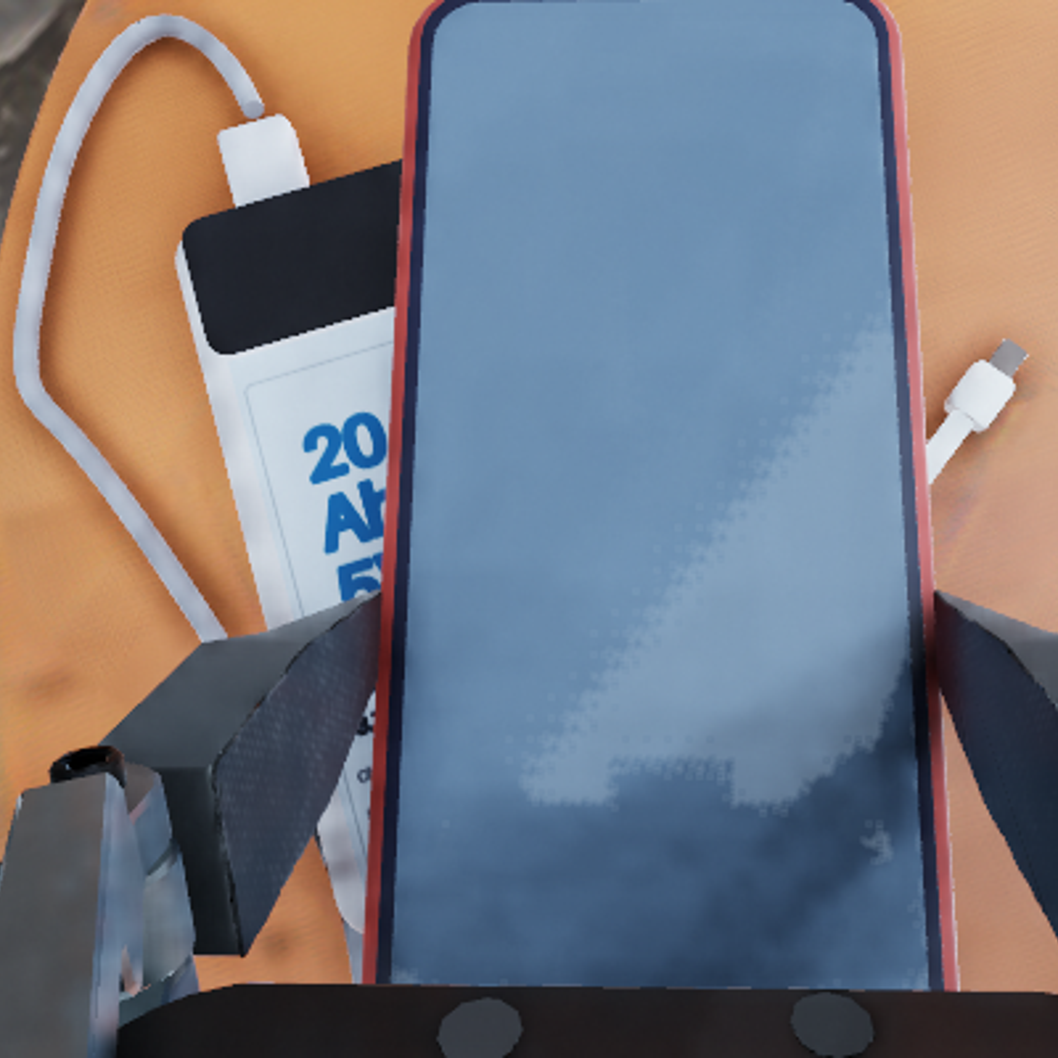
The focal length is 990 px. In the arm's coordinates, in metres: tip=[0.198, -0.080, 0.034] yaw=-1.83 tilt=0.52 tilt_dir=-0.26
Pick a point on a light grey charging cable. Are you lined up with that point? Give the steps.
Light grey charging cable: pixel (46, 202)
Spot straight below the gripper: (656, 633)
Gap right in the picture ≈ -0.141 m
Gap up in the picture ≈ 0.099 m
Picture right, in the arm's axes = (cos(yaw), sin(yaw)) = (cos(-1.83), sin(-1.83)) = (-0.256, -0.967)
Picture up, in the arm's axes = (-sin(yaw), cos(yaw)) = (0.967, -0.256)
Move = gap right × picture right + gap up × picture up = -0.141 × (-0.256, -0.967) + 0.099 × (0.967, -0.256) = (0.132, 0.111) m
New position = tip + move = (0.198, -0.080) + (0.132, 0.111) = (0.330, 0.031) m
Length of the move = √(0.132² + 0.111²) = 0.172 m
Lined up (within 0.02 m)? 0.172 ≥ 0.02, so no
